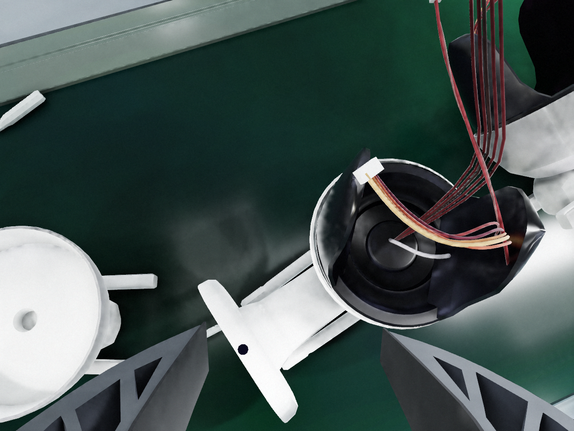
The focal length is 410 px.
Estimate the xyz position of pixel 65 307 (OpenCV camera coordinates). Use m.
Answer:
(-0.114, 0.048, 0.213)

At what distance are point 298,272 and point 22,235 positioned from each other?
0.509 feet

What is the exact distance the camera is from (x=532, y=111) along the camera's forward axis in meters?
0.235

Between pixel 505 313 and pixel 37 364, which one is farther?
pixel 505 313

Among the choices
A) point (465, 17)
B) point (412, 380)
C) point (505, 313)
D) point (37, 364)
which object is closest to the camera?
point (412, 380)

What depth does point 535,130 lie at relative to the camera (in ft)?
0.777

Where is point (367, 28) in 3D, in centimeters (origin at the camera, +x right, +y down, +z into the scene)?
(6.4, -15.0, 33.2)

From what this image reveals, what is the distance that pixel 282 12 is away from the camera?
32.8cm

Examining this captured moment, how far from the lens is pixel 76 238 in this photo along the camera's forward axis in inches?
10.84

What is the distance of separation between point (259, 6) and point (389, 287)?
24.5 cm

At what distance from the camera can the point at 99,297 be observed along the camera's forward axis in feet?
0.650

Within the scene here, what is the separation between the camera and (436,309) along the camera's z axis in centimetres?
20.1

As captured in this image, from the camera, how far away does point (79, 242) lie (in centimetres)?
27.5

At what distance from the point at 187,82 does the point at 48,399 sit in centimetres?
22.5

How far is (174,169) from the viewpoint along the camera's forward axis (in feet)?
0.958

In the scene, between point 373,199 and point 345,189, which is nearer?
point 345,189

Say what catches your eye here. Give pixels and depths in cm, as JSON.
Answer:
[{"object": "white holder", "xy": [303, 311], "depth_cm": 23.0}]

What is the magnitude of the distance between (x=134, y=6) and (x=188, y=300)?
23.2 cm
